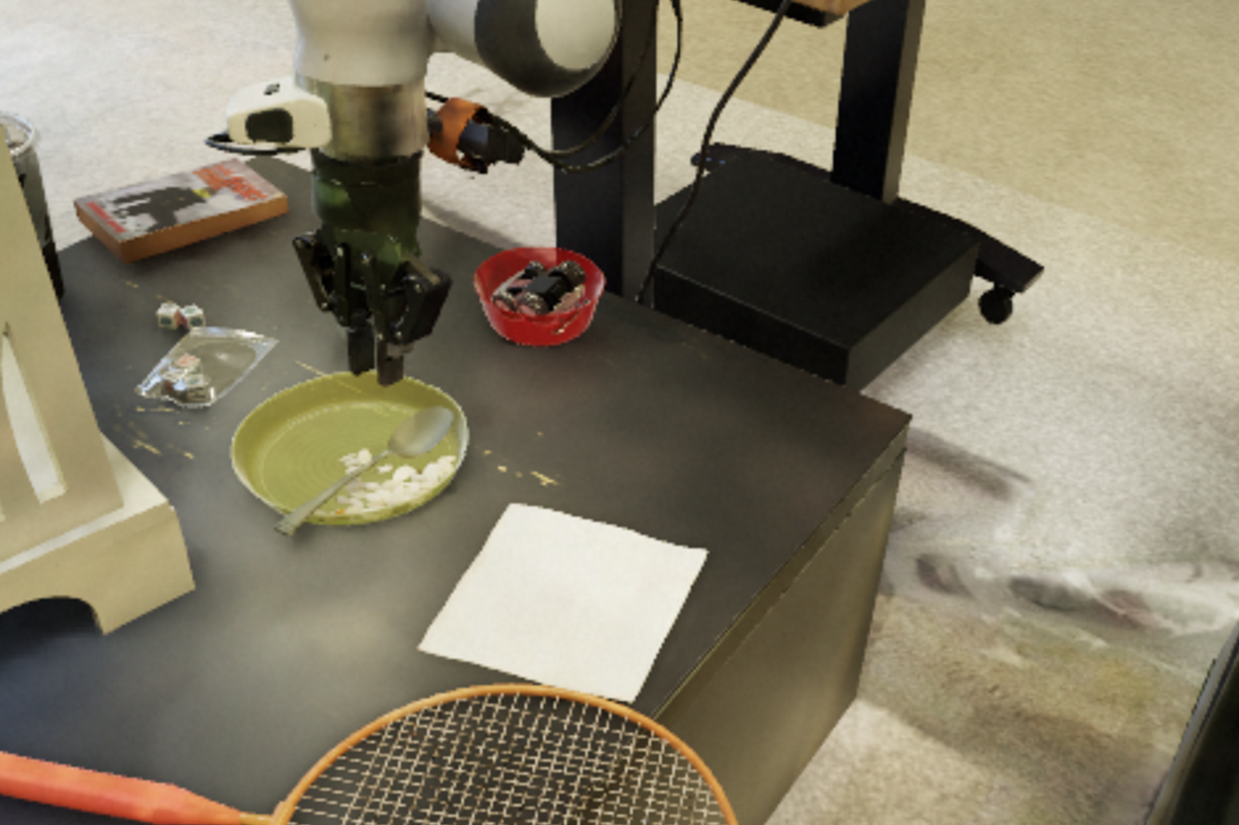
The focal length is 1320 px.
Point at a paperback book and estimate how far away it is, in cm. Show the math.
Location: (180, 196)
Opposite edges: (92, 233), (274, 186)
Size in the image = sqrt((274 - 92)^2 + (233 - 186)^2) = 188 px
Actual size ≈ 17.9 cm
Depth = focal length * actual size / size in the image = 1320 * 17.9 / 188 = 125.7 cm
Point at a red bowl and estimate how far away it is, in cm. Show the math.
Location: (576, 320)
Opposite edges: (479, 296), (600, 296)
Size in the image = 600 - 479 = 121 px
Actual size ≈ 11.3 cm
Depth = focal length * actual size / size in the image = 1320 * 11.3 / 121 = 123.3 cm
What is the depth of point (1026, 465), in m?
1.82
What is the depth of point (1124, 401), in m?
1.96
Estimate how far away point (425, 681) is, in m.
0.93
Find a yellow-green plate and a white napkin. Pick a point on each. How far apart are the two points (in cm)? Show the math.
Yellow-green plate: pixel (272, 454), depth ≈ 108.6 cm
White napkin: pixel (610, 581), depth ≈ 101.3 cm
Gap in the image plane ≈ 30.3 cm
Depth gap = 108.6 - 101.3 = 7.3 cm
Total distance = sqrt(gap in the image plane^2 + depth gap^2) = sqrt(30.3^2 + 7.3^2) = 31.2 cm
